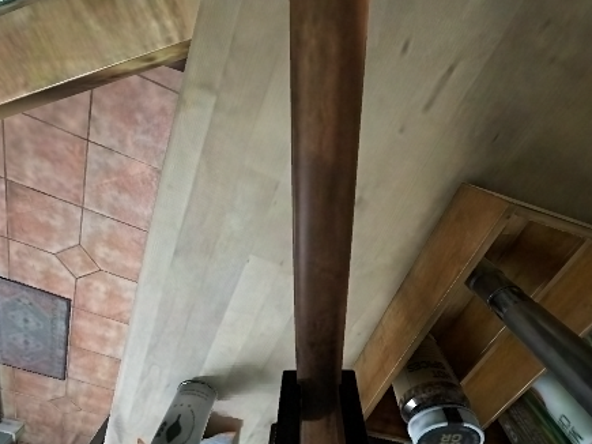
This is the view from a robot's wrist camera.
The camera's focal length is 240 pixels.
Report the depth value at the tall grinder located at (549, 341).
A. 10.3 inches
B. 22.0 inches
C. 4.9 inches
C. 4.9 inches

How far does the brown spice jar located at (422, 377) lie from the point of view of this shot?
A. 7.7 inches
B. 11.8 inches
A. 7.7 inches

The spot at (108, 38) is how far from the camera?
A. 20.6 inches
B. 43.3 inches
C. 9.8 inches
C. 9.8 inches

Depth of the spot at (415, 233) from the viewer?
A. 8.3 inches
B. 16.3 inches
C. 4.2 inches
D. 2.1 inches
A. 8.3 inches

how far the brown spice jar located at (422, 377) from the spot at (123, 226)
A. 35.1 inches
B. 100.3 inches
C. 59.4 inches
C. 59.4 inches

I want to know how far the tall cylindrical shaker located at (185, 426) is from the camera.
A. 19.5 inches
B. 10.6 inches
B. 10.6 inches

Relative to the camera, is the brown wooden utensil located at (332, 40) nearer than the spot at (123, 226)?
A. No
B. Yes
B. Yes

